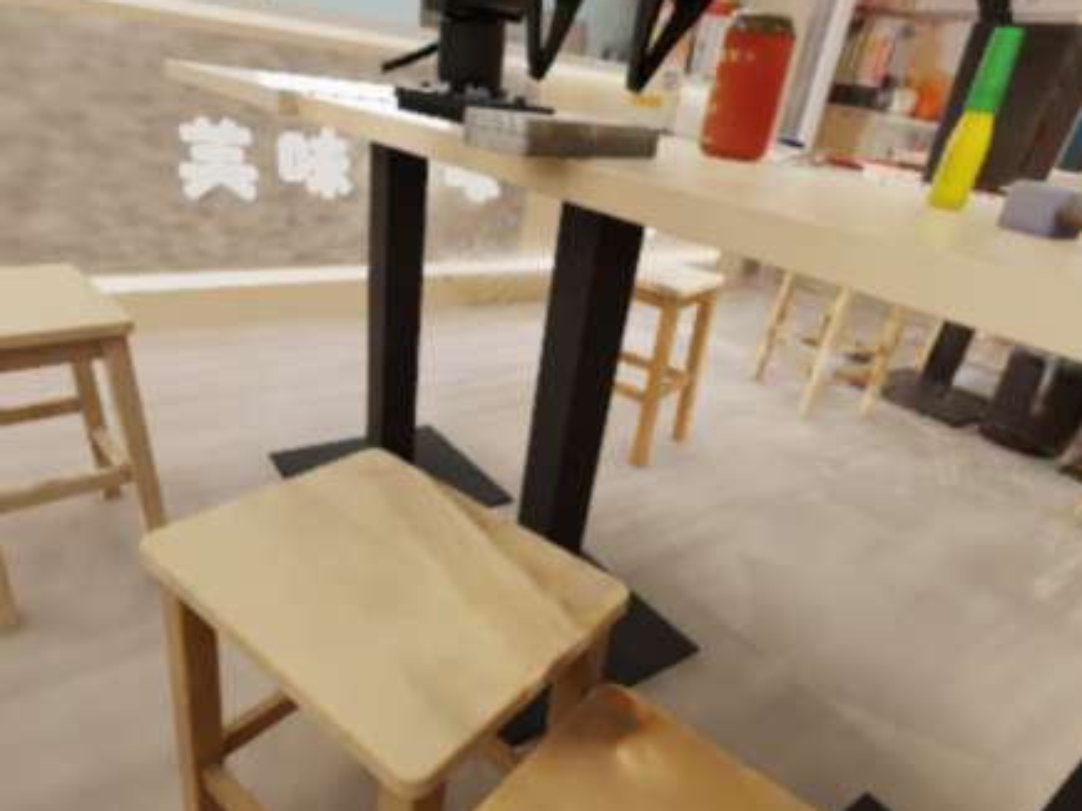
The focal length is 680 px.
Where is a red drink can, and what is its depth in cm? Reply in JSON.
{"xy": [767, 48], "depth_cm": 58.2}
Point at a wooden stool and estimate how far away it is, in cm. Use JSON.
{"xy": [670, 277], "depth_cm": 156.0}
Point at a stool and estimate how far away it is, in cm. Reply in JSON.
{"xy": [75, 327], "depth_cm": 89.3}
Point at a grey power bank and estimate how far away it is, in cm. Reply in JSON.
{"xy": [580, 135], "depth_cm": 44.0}
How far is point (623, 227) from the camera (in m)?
0.81
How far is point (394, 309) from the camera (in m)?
1.26
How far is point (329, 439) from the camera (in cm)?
162.2
